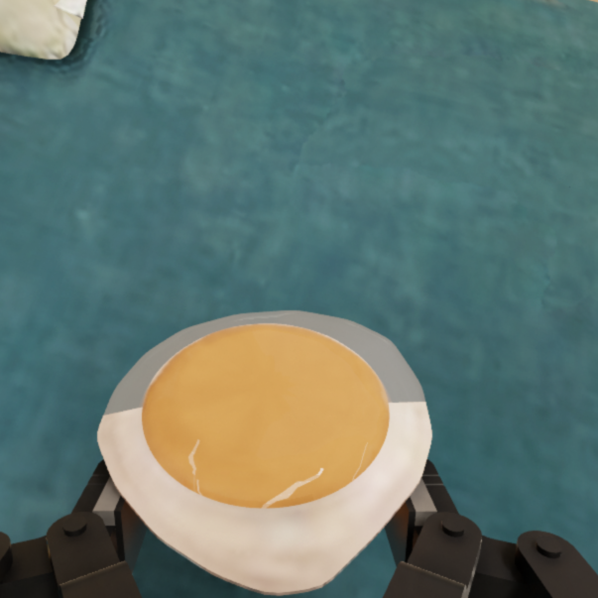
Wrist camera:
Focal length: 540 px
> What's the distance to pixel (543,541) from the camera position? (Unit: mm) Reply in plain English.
The estimated depth of pixel (543,541) from the camera is 116 mm.
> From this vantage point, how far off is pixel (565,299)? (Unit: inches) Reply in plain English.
The distance from the camera to pixel (565,299) is 11.3 in.
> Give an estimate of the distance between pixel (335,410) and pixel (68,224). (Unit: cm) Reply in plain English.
In the real scene, pixel (335,410) and pixel (68,224) are separated by 18.9 cm, point to point.
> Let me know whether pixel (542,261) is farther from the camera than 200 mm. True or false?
True.
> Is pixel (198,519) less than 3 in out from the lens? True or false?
False.
